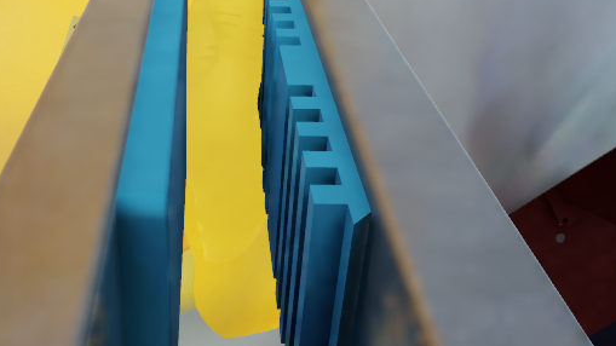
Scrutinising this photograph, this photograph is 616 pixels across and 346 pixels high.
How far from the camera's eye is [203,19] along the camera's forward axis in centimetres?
7.9

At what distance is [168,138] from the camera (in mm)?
46

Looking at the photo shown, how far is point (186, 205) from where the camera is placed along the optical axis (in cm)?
9.1

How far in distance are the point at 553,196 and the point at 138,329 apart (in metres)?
0.919

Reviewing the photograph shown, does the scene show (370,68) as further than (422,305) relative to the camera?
Yes

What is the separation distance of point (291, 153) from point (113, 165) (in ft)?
0.054

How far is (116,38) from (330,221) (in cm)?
2.7

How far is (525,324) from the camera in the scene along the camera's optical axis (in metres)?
0.033

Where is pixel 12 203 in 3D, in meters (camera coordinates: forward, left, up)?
(0.037, 0.016, -0.002)

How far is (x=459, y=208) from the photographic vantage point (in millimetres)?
41

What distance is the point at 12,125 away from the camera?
27.1 centimetres

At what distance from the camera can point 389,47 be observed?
0.195 ft

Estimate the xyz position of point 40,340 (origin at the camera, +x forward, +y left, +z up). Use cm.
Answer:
(2.9, 1.1, -0.7)

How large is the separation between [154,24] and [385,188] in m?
0.031

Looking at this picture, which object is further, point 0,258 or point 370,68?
point 370,68

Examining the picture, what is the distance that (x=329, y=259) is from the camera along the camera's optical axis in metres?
0.045

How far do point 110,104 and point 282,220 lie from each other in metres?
0.018

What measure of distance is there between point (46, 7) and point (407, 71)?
0.796 feet

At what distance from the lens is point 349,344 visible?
0.156 feet

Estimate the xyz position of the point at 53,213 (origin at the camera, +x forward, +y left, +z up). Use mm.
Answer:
(37, 14, -2)
